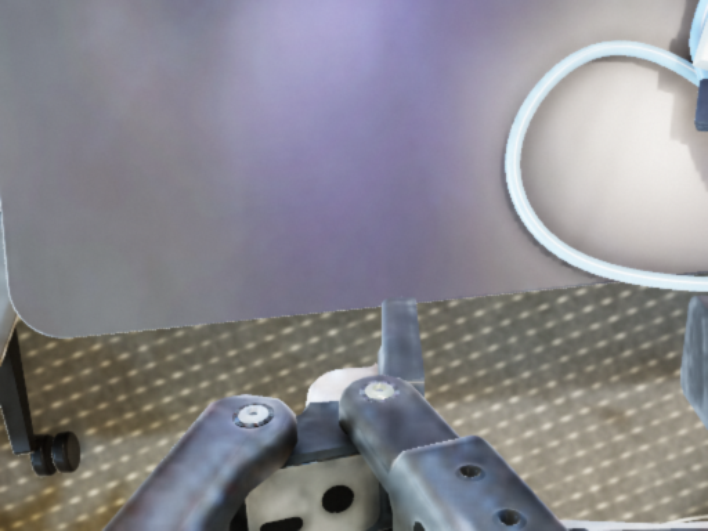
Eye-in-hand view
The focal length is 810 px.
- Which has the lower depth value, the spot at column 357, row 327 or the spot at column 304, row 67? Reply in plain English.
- Between the spot at column 357, row 327 and the spot at column 304, row 67, the one closer to the camera is the spot at column 304, row 67.
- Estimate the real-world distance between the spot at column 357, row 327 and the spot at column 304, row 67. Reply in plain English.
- In the real scene, the spot at column 357, row 327 and the spot at column 304, row 67 are separated by 70.2 centimeters, point to point.
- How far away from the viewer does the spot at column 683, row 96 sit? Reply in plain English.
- The camera is separated from the spot at column 683, row 96 by 32.0 centimeters.
